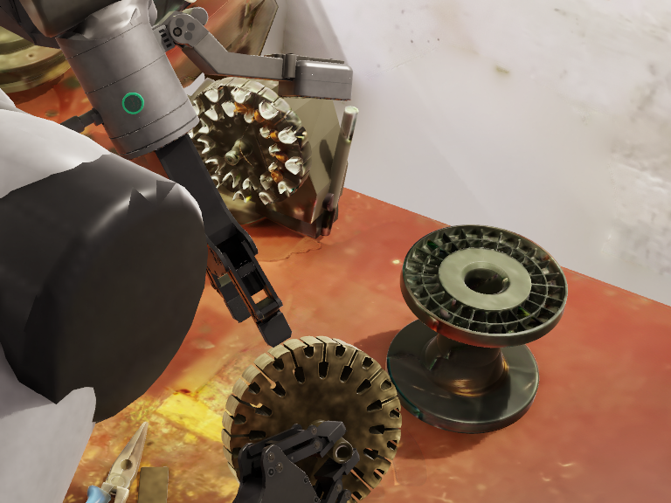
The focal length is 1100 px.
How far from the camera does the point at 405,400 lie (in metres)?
0.97

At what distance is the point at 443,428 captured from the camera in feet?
3.15

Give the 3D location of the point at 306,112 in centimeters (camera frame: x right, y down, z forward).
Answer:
(-2.8, -13.2, 104.3)

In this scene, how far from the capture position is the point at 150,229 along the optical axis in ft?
1.06

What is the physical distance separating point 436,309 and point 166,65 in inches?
12.74

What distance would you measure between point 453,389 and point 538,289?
0.12 m

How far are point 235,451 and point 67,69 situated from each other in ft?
2.24

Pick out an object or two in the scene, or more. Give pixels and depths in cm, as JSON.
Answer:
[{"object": "blue handled pliers", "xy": [125, 475], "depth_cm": 88.7}, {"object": "black wire spool", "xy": [460, 354], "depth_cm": 95.6}]

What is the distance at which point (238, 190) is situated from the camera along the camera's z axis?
41.95 inches

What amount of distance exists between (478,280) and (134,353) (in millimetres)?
642

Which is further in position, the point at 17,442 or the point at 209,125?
the point at 209,125

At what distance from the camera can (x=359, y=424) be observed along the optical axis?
797 millimetres

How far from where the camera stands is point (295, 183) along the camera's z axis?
1.02 meters

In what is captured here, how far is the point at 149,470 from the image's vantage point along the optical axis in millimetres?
900

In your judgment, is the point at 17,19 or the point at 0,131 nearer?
the point at 0,131

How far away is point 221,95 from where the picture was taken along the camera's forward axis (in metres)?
1.00

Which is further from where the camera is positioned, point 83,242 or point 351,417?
point 351,417

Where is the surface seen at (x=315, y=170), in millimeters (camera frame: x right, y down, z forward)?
(-19, -77, 1056)
